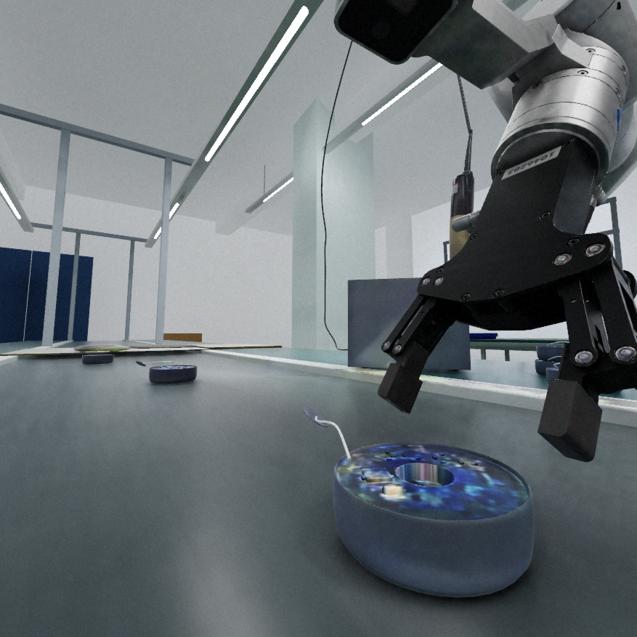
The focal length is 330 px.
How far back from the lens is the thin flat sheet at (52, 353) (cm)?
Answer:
101.7 centimetres
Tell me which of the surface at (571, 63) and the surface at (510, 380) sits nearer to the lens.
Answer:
The surface at (571, 63)
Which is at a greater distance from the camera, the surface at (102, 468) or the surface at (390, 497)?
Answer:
The surface at (102, 468)
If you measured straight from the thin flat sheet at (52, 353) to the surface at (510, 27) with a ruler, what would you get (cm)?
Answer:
125.3 centimetres
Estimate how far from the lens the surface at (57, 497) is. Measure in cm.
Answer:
15.3 centimetres
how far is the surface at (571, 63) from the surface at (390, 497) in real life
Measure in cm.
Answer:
23.7 centimetres
